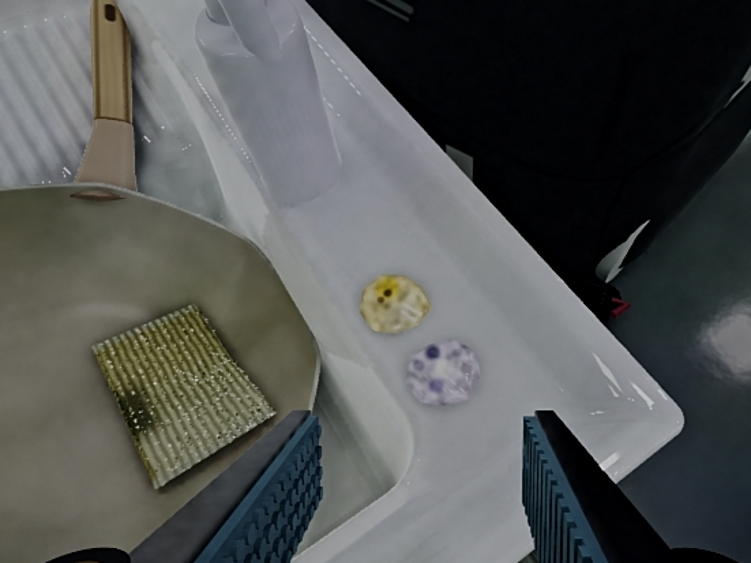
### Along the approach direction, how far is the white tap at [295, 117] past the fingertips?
about 0.16 metres

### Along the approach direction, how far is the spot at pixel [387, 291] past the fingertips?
about 0.16 metres

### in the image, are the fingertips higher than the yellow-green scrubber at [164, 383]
no

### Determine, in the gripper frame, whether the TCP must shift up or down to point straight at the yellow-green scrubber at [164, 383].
down

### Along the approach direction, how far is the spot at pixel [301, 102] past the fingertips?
about 0.15 metres

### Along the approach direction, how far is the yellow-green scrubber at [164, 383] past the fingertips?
about 0.27 metres

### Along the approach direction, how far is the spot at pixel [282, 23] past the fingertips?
about 0.13 metres

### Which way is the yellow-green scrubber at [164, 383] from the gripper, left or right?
left

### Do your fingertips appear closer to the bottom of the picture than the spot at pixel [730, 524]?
no

